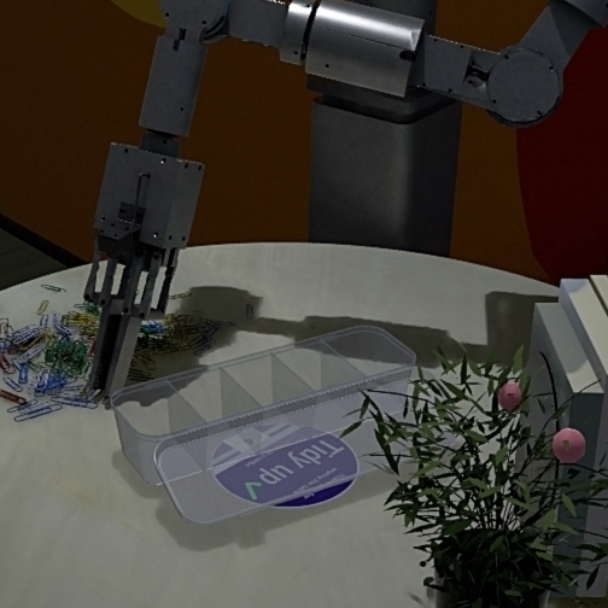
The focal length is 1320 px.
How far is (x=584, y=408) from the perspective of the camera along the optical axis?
92.9 centimetres

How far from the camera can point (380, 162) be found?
5.105 feet

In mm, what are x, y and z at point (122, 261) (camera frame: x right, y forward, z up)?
(-168, 1210, 40)

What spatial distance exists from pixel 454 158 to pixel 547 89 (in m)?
0.453

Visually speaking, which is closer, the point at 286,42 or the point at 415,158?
the point at 286,42

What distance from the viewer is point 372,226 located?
1.598 metres

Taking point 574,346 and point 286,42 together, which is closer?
point 574,346

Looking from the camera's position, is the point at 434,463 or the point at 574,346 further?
the point at 574,346

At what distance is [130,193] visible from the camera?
1194 mm

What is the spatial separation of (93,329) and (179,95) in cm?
29.4

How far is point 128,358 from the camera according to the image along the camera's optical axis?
122.7 centimetres

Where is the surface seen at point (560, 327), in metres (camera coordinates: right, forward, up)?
(0.192, 1.006, -0.017)

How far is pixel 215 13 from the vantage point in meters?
1.177

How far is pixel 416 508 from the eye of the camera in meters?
0.820

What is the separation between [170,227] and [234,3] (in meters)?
0.219

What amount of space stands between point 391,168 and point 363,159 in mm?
39

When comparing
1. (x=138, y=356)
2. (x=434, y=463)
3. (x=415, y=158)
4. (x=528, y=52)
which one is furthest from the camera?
(x=415, y=158)

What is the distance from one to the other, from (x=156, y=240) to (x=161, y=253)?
0.046 ft

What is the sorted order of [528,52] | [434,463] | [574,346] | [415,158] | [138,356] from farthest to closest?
[415,158], [138,356], [528,52], [574,346], [434,463]

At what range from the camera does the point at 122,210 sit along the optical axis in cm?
119.3

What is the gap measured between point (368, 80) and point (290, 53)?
0.076 m

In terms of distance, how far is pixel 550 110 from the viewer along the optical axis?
3.981 ft

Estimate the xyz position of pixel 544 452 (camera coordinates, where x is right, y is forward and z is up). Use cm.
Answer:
(15.9, 88.7, -9.9)
